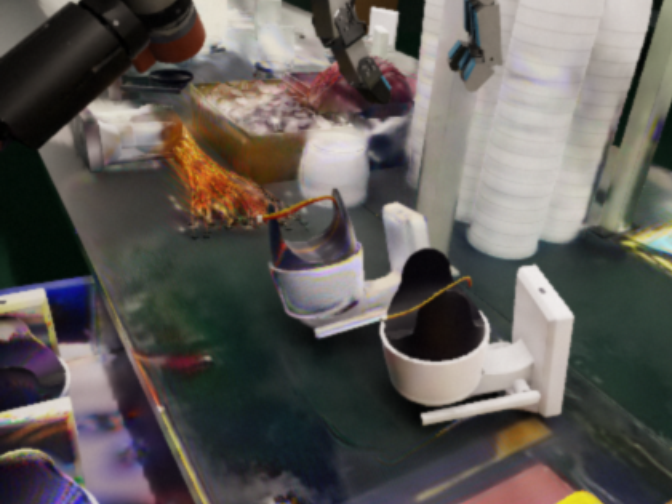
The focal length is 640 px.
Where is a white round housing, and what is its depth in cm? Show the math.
Position in the image: (333, 252)
Edges: (270, 273), (356, 240)
Size in the image = √((356 − 270)² + (273 − 240)²) = 92 px
Physical size ≈ 10.5 cm
Distance = focal length × physical size ÷ size in the image = 640 × 10.5 ÷ 92 = 73.0 cm
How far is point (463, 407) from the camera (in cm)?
65.6
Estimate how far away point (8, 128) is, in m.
0.572
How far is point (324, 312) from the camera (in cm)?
72.7
